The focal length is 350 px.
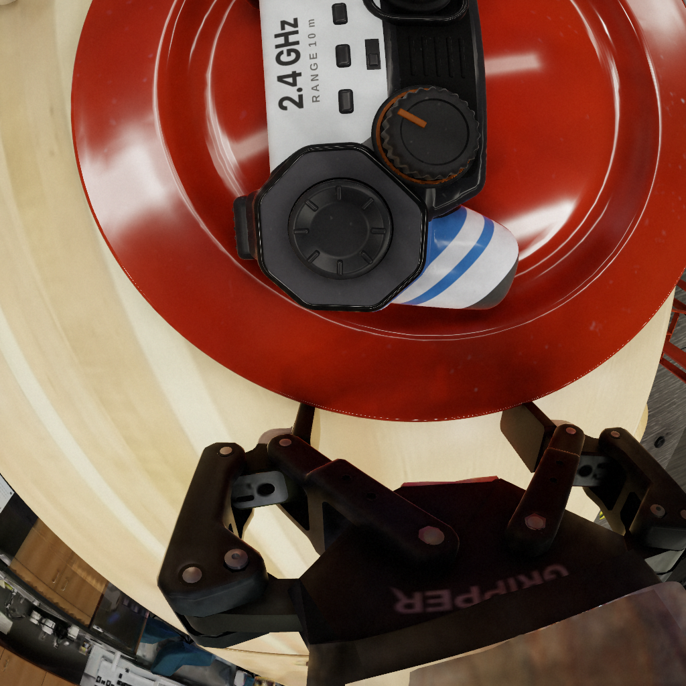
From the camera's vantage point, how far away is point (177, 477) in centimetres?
20.2

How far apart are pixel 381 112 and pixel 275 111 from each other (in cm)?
2.7

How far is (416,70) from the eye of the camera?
0.07m

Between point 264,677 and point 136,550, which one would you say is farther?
point 264,677

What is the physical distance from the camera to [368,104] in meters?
0.07

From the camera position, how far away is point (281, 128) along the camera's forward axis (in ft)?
0.25

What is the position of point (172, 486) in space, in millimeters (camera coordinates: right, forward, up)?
(-115, 207, -97)

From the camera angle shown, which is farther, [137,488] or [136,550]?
[136,550]

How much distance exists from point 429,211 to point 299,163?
0.04 m

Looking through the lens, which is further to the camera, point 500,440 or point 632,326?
point 500,440

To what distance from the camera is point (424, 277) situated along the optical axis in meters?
0.10

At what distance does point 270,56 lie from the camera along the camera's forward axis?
0.221ft

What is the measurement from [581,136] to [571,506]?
258mm

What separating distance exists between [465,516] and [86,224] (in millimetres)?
182

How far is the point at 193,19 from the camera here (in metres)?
0.08

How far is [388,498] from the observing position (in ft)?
0.25

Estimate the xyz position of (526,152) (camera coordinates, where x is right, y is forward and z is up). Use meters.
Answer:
(0.068, 0.106, 0.071)

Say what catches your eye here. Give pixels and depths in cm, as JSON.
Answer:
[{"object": "video game controller", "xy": [406, 87], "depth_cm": 7.0}]
